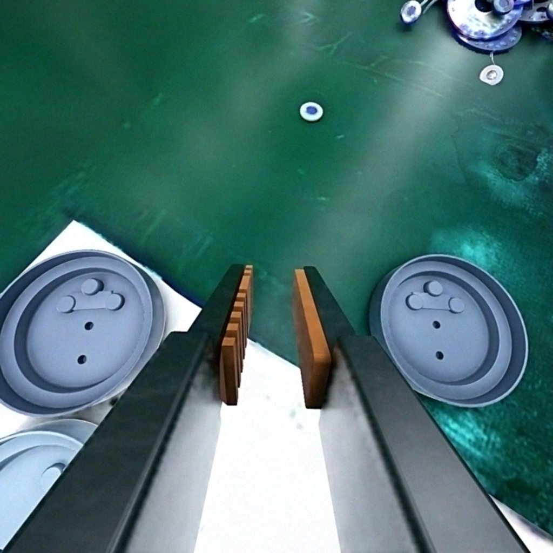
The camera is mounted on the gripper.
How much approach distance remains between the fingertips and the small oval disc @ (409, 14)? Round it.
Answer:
approximately 0.16 metres
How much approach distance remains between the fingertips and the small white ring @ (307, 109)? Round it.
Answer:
approximately 0.11 metres
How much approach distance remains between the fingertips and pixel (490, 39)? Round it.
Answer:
approximately 0.16 metres
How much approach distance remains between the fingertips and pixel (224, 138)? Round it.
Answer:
approximately 0.09 metres
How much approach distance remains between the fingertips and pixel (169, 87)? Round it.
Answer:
approximately 0.12 metres
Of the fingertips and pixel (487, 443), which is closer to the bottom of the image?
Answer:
pixel (487, 443)
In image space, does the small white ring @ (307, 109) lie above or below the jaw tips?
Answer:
above
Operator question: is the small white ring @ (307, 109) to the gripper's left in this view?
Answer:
no
